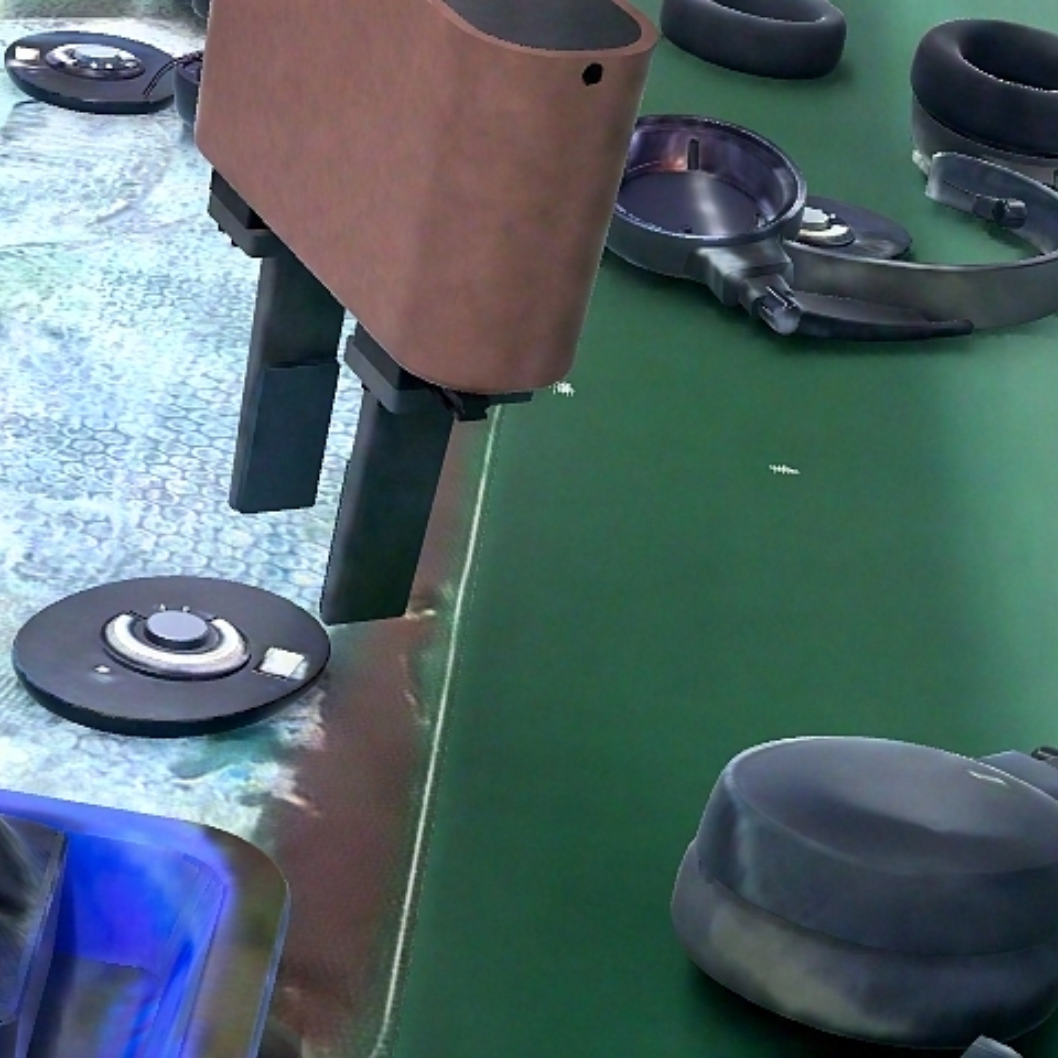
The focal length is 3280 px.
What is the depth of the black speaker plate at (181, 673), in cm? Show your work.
Physical size ≈ 9.0 cm
Edge pixels: (11, 656), (330, 656)
Size in pixels = 330 - 11 = 319 px
Distance = focal length × physical size / size in pixels = 3280 × 9.0 / 319 = 92.5 cm
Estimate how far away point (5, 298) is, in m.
1.15
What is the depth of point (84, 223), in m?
1.23
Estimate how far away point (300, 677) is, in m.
0.90
